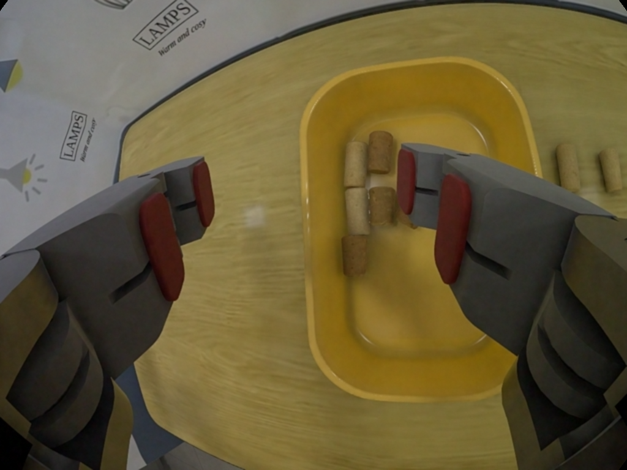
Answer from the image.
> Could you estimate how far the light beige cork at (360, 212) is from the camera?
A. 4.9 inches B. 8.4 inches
B. 8.4 inches
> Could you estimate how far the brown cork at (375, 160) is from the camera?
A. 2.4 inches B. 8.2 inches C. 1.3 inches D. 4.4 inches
B. 8.2 inches
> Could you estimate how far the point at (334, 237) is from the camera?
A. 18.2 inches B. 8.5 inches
B. 8.5 inches
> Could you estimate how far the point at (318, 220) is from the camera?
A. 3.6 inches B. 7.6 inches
B. 7.6 inches
